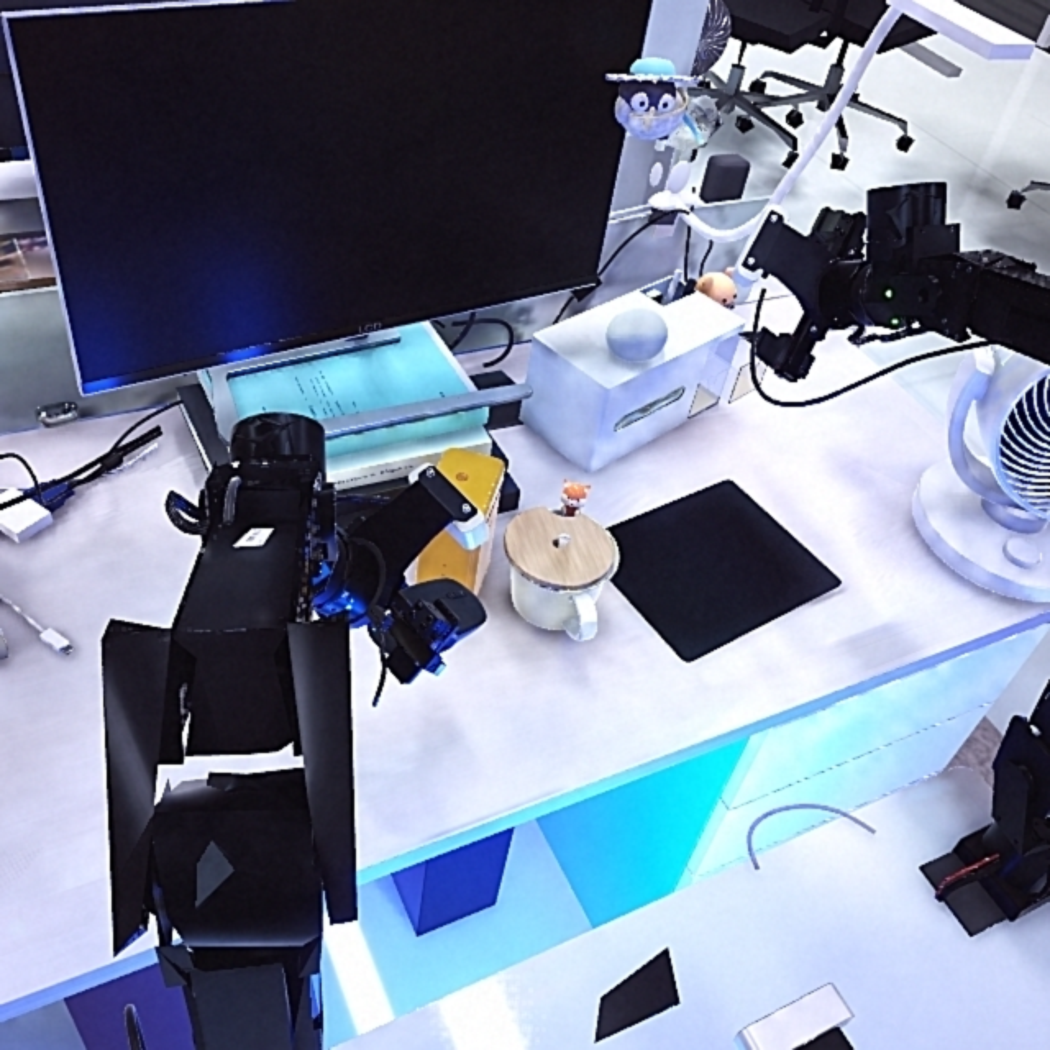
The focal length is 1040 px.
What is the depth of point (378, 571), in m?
0.72
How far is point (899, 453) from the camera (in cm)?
124.2
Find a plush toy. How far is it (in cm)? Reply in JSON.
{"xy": [648, 92], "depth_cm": 88.5}
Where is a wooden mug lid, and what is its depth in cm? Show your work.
Pixel: (583, 566)
Edges: (503, 540), (613, 559)
Apparent span = sqrt((613 - 503)^2 + (559 - 540)^2) = 112 px
Physical span ≈ 10.1 cm
Distance = focal length * physical span / apparent span = 1040 * 10.1 / 112 = 93.8 cm
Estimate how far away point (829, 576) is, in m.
1.07
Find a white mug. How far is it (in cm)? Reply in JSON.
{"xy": [561, 607], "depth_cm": 94.2}
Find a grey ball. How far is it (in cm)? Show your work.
Pixel: (647, 333)
Edges: (605, 334), (667, 334)
Apparent span = 667 - 605 = 62 px
Physical span ≈ 6.4 cm
Distance = focal length * physical span / apparent span = 1040 * 6.4 / 62 = 107.4 cm
